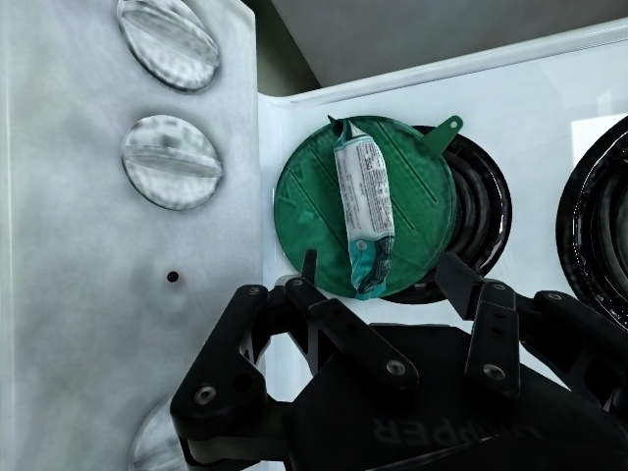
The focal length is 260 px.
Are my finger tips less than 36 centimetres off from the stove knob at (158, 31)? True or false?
true
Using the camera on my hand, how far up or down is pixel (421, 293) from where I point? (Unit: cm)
About 8.3 centimetres down.
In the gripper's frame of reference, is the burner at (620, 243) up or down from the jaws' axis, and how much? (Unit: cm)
The gripper's vertical error to the burner at (620, 243), expressed in its own frame, is 1.3 centimetres down.
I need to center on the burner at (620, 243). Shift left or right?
Looks like right.
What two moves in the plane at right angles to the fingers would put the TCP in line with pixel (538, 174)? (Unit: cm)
16.6 centimetres to the right and 3.8 centimetres up, roughly.
